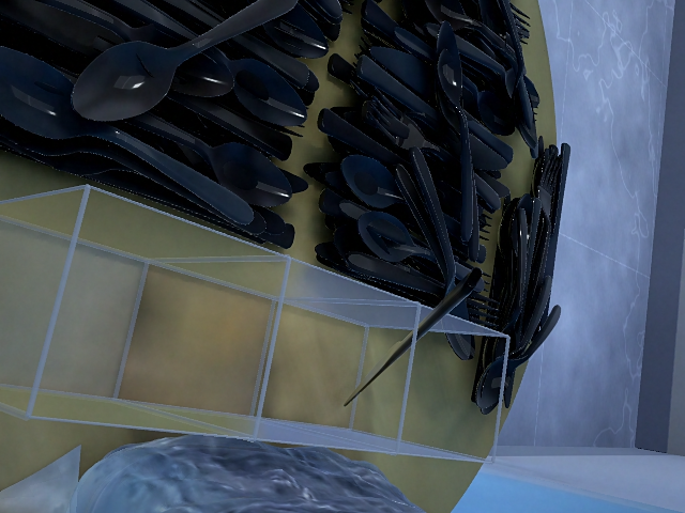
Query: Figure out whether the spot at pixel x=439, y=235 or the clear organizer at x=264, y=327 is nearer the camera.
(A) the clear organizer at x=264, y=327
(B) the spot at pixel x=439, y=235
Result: A
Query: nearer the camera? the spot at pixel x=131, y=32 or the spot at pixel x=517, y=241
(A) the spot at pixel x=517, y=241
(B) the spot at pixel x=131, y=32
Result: B
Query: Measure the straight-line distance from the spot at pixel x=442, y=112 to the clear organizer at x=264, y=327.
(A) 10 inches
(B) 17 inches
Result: A
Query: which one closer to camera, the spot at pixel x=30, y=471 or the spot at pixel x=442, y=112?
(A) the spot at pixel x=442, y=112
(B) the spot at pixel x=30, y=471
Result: B
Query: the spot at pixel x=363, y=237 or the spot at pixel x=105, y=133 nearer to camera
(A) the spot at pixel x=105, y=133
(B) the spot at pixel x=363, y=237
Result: A
